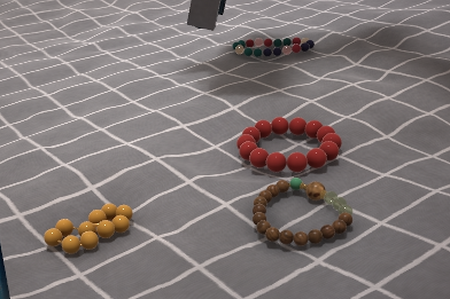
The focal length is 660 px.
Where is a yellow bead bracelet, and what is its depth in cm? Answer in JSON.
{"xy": [122, 221], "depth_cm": 38.8}
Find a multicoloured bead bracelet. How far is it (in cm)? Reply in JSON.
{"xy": [295, 42], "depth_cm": 66.8}
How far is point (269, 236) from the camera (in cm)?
36.7
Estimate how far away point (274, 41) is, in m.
0.673
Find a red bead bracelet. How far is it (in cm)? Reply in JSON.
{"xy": [271, 160], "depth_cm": 43.4}
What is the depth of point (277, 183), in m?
0.410
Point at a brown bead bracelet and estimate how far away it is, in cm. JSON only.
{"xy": [346, 219], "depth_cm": 37.1}
